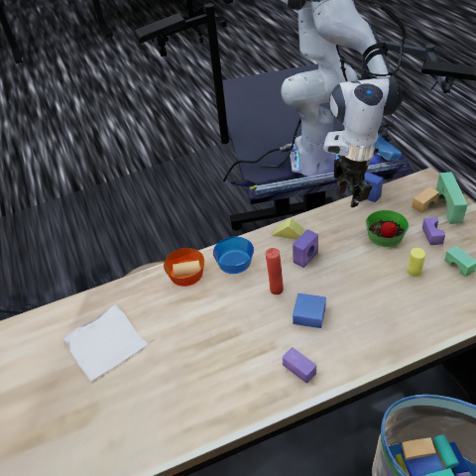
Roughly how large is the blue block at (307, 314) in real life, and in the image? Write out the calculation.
Real size ~ 8.4 cm
Opposite edges: (306, 326), (311, 294)
Apparent size = sqrt((311 - 306)**2 + (326 - 294)**2) = 32 px
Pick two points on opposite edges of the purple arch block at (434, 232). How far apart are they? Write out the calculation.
Real size ~ 8.3 cm
Opposite edges: (427, 218), (439, 243)
Apparent size = sqrt((439 - 427)**2 + (243 - 218)**2) = 28 px
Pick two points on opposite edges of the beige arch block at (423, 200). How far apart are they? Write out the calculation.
Real size ~ 8.6 cm
Opposite edges: (414, 208), (437, 191)
Apparent size = sqrt((437 - 414)**2 + (208 - 191)**2) = 29 px
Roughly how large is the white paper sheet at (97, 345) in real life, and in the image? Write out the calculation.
Real size ~ 17.0 cm
Opposite edges: (75, 360), (131, 325)
Apparent size = sqrt((131 - 75)**2 + (360 - 325)**2) = 66 px
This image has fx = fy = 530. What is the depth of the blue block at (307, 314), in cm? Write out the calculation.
Distance from the camera = focal length * real size / apparent size = 530 * 8.4 / 32 = 139.1 cm
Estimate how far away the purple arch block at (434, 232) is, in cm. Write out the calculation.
Distance from the camera = focal length * real size / apparent size = 530 * 8.3 / 28 = 157.1 cm
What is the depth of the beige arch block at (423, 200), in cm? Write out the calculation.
Distance from the camera = focal length * real size / apparent size = 530 * 8.6 / 29 = 157.2 cm
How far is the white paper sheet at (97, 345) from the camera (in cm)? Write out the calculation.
Distance from the camera = focal length * real size / apparent size = 530 * 17.0 / 66 = 136.5 cm
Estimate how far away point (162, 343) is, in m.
1.39
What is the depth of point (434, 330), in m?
1.32
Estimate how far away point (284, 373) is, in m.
1.29
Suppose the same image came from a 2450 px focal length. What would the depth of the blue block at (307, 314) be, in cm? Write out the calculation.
Distance from the camera = focal length * real size / apparent size = 2450 * 8.4 / 32 = 643.1 cm
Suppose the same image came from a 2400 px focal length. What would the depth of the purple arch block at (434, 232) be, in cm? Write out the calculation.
Distance from the camera = focal length * real size / apparent size = 2400 * 8.3 / 28 = 711.4 cm
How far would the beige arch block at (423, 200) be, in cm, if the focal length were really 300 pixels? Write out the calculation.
Distance from the camera = focal length * real size / apparent size = 300 * 8.6 / 29 = 89.0 cm
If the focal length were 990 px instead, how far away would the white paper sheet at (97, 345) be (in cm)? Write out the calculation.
Distance from the camera = focal length * real size / apparent size = 990 * 17.0 / 66 = 255.0 cm
